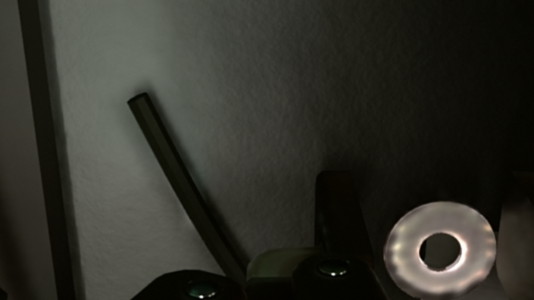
**How far should the fingers shift up or down, in the wrist frame, to be in line with the surface at (422, 221) in millimeters?**
4 down

**Would you say the surface at (478, 239) is left or right of the gripper?**
right

**Along the approach axis, how far is the washer ahead of the jaws in millimeters? Leave out the unit.**
5

**fingertips—the surface at (397, 233) distance in millimeters? Leave out the unit.**
9

**How far ahead of the fingertips is the surface at (422, 221), measured along the gripper's pointing direction in millimeters? Leave out the unit.**
5

**sideways move needed to align with the washer in millimeters?**
6 to the right

